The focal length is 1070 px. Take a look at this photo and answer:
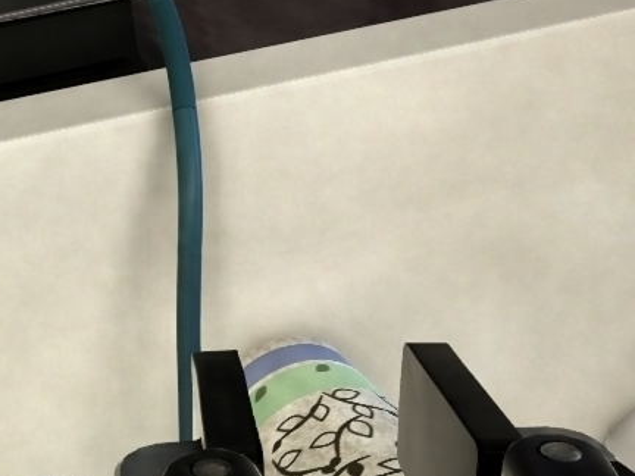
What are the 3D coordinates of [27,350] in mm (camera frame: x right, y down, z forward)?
(-105, 41, 378)

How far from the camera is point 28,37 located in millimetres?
385

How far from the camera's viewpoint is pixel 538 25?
1.333 ft

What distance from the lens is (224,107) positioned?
36.7 centimetres

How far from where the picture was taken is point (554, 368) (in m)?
0.485

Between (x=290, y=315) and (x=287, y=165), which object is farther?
(x=290, y=315)

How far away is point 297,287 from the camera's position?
0.412 meters

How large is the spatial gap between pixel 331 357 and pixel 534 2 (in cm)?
15.6

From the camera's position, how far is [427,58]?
390mm

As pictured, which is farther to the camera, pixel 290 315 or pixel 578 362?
pixel 578 362

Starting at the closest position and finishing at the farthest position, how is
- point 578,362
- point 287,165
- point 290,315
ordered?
point 287,165
point 290,315
point 578,362

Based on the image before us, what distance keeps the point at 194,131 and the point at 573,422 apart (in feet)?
0.829

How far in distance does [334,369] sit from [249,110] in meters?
0.101

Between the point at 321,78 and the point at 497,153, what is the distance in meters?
0.082

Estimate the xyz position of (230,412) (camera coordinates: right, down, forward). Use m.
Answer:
(-0.012, 0.024, 0.145)

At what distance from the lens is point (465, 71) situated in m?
0.399

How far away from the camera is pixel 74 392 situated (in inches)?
15.52

